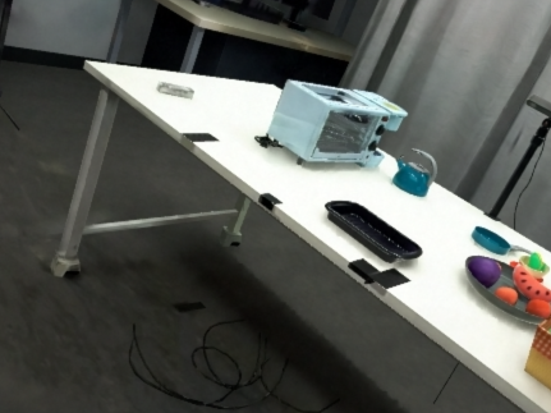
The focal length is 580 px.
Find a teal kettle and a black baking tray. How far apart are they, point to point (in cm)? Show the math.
Teal kettle: pixel (411, 182), depth ≈ 183.3 cm
Black baking tray: pixel (377, 230), depth ≈ 145.3 cm
Gap across the image ≈ 20.6 cm
Depth gap = 183.3 - 145.3 = 38.0 cm
Distance = sqrt(gap across the image^2 + depth gap^2) = sqrt(20.6^2 + 38.0^2) = 43.2 cm
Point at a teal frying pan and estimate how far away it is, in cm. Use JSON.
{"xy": [488, 235], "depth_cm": 173.3}
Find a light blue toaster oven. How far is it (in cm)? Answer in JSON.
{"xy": [303, 105], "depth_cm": 165.2}
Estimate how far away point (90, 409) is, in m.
1.590
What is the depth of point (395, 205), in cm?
169.4
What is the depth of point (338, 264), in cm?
126.0
